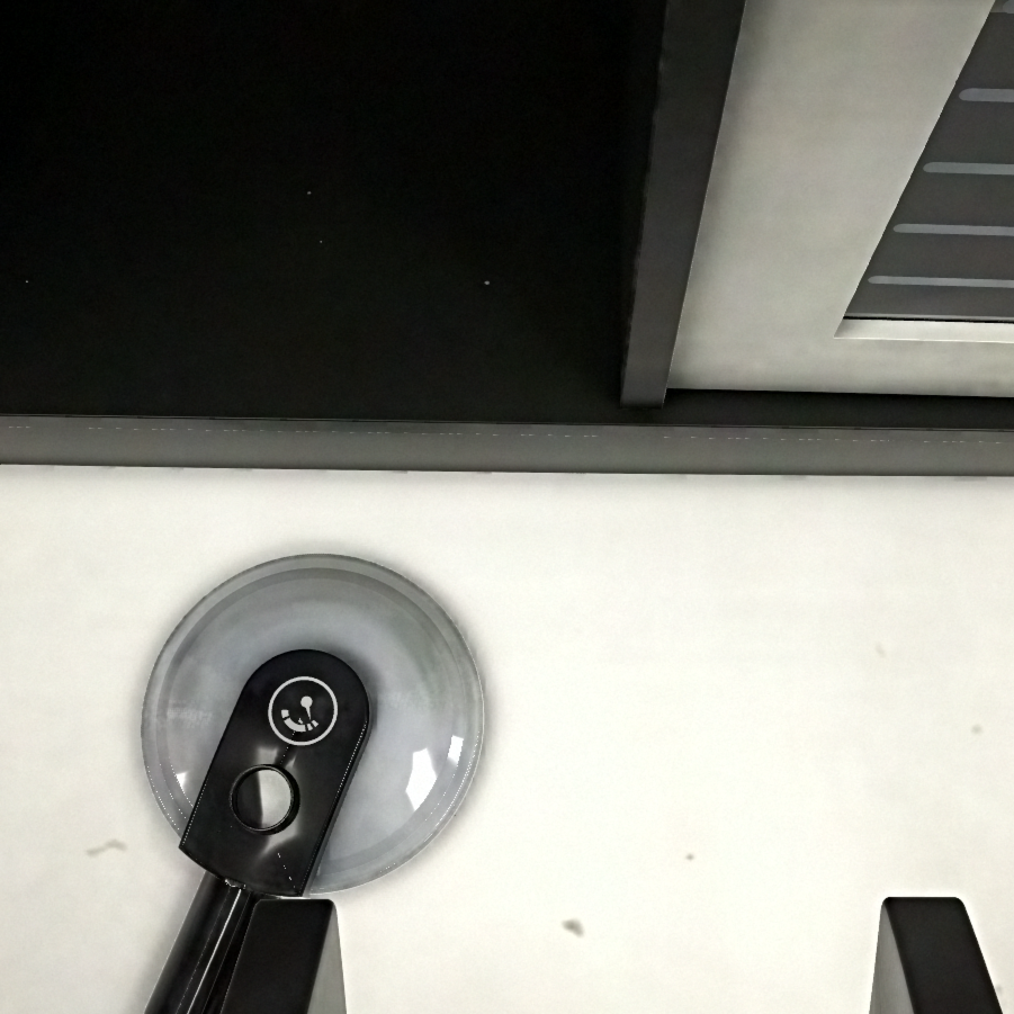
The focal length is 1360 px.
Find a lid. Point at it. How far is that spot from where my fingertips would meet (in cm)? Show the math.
Where the fingertips would meet: at (608, 963), depth ≈ 13.2 cm
Lid: at (338, 690), depth ≈ 50.2 cm
Forward = object depth - fingertip depth = 50.2 - 13.2 = 37.0 cm
Right of the fingertips ≈ -9.1 cm
Down from the fingertips ≈ 0.4 cm
Total distance = √(forward² + right² + down²) = √(37.0² + (-9.1)² + 0.4²) = 38.1 cm
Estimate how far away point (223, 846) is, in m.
0.49
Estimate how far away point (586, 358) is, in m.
0.48
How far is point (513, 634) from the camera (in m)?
0.53
